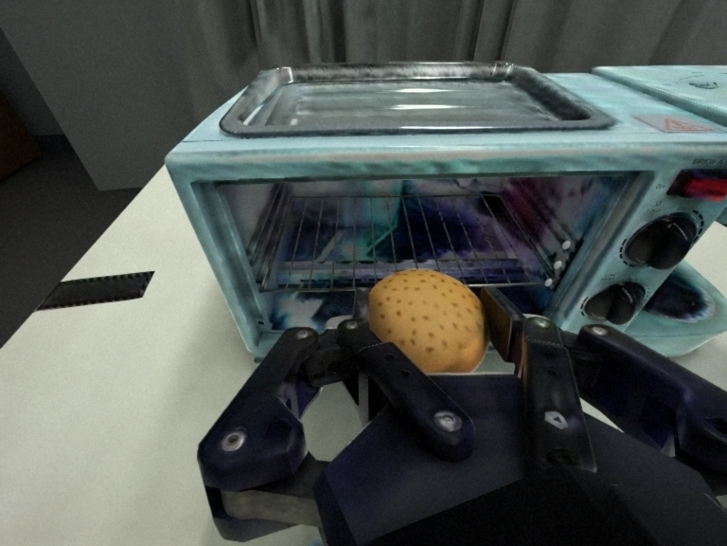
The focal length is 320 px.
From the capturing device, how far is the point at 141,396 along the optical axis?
0.915 feet

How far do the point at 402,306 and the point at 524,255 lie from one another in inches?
8.23

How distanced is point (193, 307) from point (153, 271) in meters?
0.099

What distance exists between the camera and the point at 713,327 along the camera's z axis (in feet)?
0.893

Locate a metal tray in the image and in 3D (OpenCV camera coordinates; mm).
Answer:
[544,101], at (133, -125, 233)

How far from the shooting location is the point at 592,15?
0.803 m

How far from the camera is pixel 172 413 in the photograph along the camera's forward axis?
0.875 ft

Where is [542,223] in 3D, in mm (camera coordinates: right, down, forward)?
(152, -42, 270)

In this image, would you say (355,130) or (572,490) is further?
(355,130)

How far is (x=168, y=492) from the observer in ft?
0.735

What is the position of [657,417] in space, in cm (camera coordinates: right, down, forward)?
(9.3, 4.6, 10.1)

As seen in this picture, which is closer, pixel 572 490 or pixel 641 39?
pixel 572 490

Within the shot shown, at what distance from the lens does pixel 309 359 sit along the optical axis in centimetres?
11.5

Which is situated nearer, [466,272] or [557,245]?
[557,245]

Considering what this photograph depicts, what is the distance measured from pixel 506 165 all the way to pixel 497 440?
0.466 ft

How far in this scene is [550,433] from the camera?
70 mm

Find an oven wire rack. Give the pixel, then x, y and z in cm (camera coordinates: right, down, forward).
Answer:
(486, 285), at (9.6, 1.0, 24.9)

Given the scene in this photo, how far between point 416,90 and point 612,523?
285 mm

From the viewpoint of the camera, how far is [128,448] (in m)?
0.246
